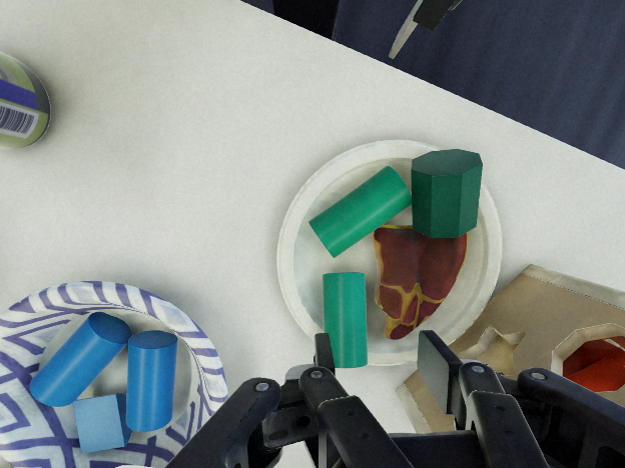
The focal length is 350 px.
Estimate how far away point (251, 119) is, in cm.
21.7
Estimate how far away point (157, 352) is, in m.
0.22
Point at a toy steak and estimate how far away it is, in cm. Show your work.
Position in the image: (429, 280)
Opposite edges: (375, 282), (454, 282)
Span in pixels = 454 - 375 = 79 px
Physical span: about 5.4 cm
Distance = focal length * physical span / span in pixels = 350 * 5.4 / 79 = 23.9 cm
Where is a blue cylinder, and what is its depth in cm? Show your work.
Position in the image: (142, 413)
Opposite edges: (149, 431), (153, 330)
Span in pixels = sqrt((153 - 149)^2 + (431 - 330)^2) = 101 px
Physical span: about 6.6 cm
Distance = focal length * physical span / span in pixels = 350 * 6.6 / 101 = 22.9 cm
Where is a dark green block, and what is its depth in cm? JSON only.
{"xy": [453, 176], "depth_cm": 18.4}
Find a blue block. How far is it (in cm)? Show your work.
Position in the image: (93, 420)
Opposite edges: (98, 396), (107, 448)
Span in pixels = sqrt((107 - 98)^2 + (448 - 396)^2) = 53 px
Physical span: about 3.7 cm
Distance = focal length * physical span / span in pixels = 350 * 3.7 / 53 = 24.4 cm
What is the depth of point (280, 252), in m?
0.22
